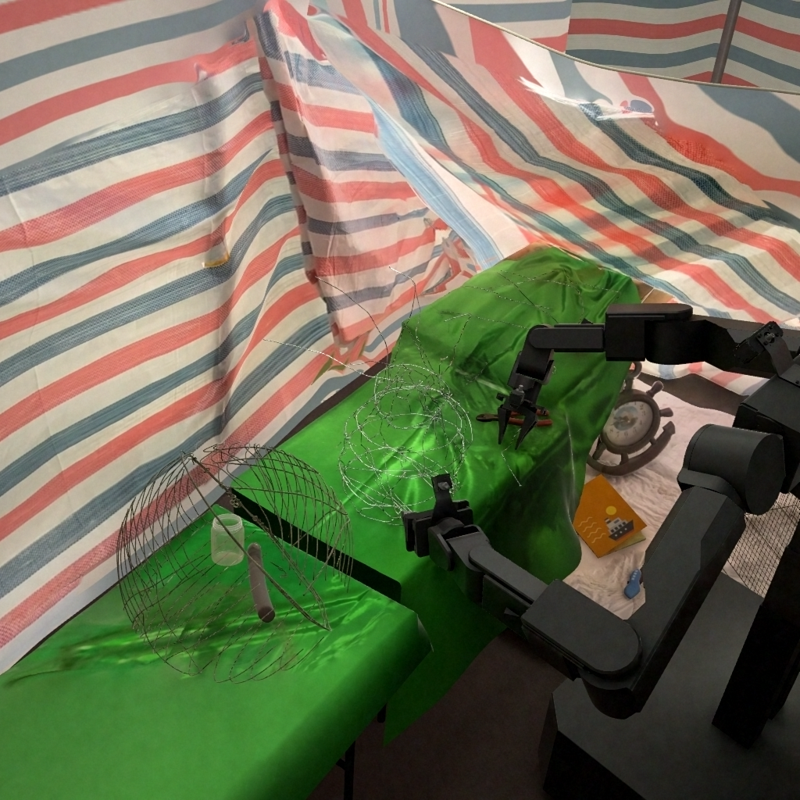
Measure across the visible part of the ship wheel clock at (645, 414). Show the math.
True span ≈ 28.9 cm
Endpoints: (616, 475), (661, 382)
Apparent span = √((661 − 616)² + (475 − 382)²) = 103 px
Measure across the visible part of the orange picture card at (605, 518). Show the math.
True span ≈ 15.6 cm
Endpoints: (582, 539), (626, 502)
Apparent span = √((626 − 582)² + (539 − 502)²) = 57 px
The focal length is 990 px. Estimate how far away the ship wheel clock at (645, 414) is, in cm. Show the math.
Depth = focal length × true span ÷ apparent span = 990 × 28.9 ÷ 103 = 277.8 cm
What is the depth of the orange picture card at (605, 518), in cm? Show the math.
Depth = focal length × true span ÷ apparent span = 990 × 15.6 ÷ 57 = 270.9 cm
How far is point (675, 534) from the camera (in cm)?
138.4
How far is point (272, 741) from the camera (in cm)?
148.5
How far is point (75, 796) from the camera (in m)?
1.400
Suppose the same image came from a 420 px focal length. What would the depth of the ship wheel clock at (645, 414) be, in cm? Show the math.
Depth = focal length × true span ÷ apparent span = 420 × 28.9 ÷ 103 = 117.8 cm
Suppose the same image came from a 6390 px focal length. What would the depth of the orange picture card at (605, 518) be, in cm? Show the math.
Depth = focal length × true span ÷ apparent span = 6390 × 15.6 ÷ 57 = 1748.8 cm
